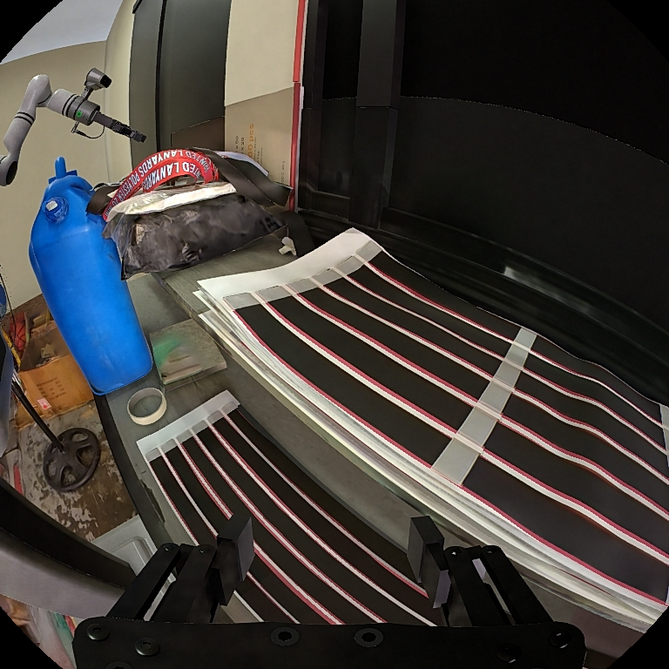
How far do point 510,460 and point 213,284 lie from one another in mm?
263

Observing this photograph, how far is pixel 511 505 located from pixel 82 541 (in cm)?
82.6

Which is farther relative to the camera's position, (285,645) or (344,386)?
(344,386)

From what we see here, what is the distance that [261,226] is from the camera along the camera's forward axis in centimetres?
42.1

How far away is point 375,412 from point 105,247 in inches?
20.74

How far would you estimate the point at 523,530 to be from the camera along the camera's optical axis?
100 millimetres

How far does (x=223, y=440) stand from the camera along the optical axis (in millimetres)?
471

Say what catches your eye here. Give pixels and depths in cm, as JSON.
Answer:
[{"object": "stand fan", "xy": [72, 452], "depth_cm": 104.1}, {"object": "blue plastic jerry can", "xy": [73, 279], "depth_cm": 36.2}, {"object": "cream masking tape roll", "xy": [156, 417], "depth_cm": 48.5}, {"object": "black plastic bag", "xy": [221, 219], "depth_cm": 36.3}]

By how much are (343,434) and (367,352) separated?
0.218ft

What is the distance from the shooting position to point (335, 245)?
0.345 m

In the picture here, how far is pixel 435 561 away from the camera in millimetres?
61

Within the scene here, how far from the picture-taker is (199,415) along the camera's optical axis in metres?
0.507

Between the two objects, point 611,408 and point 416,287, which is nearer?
point 611,408

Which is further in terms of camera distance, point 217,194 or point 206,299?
point 217,194

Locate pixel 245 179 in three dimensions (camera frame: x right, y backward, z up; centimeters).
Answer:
(-12.6, -36.7, 21.8)

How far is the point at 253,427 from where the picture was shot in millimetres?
499

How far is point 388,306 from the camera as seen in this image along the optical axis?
279 mm

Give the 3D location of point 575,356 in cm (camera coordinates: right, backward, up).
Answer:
(23.8, -22.6, -2.2)
